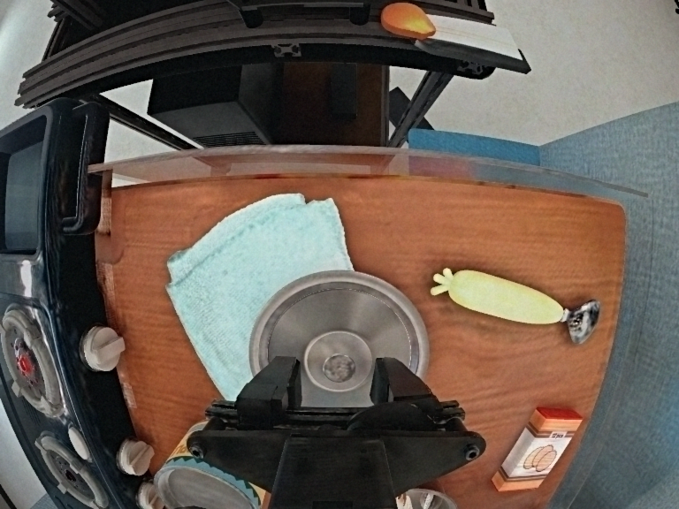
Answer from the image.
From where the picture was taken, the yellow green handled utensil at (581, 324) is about 6in away.
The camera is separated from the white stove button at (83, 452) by 5in.
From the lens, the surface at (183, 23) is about 6in away.
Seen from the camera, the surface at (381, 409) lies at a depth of 3in.
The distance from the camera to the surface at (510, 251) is 6in.
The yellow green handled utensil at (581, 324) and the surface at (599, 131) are 10in apart.
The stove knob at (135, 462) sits 6in from the camera.
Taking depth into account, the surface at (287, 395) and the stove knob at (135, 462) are 7in apart.
